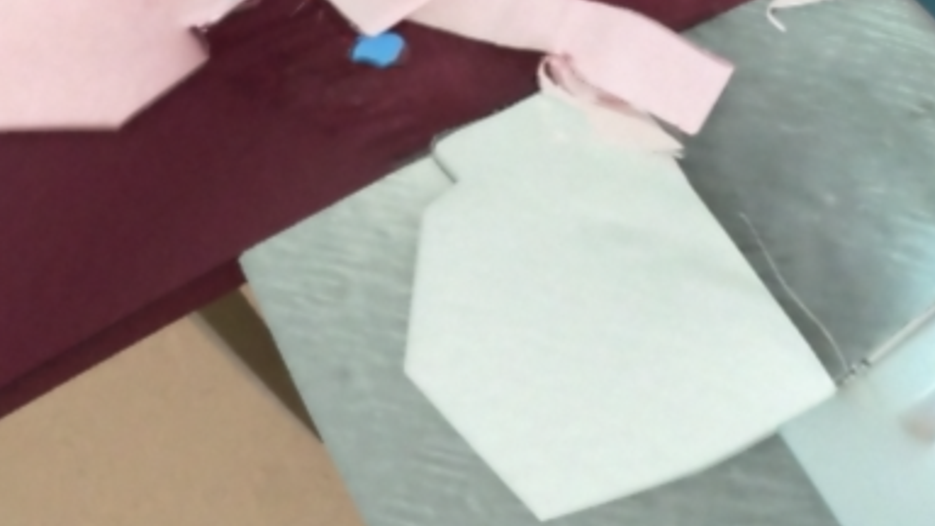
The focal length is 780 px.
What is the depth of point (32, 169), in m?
0.429
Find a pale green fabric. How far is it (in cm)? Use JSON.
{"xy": [580, 342], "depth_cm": 36.4}
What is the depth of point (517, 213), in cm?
39.5
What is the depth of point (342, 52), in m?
0.462
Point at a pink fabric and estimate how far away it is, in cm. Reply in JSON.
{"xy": [84, 20], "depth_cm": 46.3}
